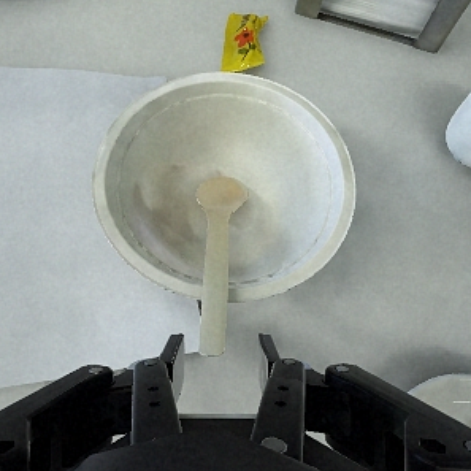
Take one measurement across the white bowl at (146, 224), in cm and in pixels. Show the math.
Physical size ≈ 15.3 cm
Opposite edges: (91, 187), (354, 187)
Size in pixels = 354 - 91 = 263 px
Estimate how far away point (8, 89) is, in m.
0.30
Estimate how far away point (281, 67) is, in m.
0.32
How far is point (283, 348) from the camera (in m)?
0.22
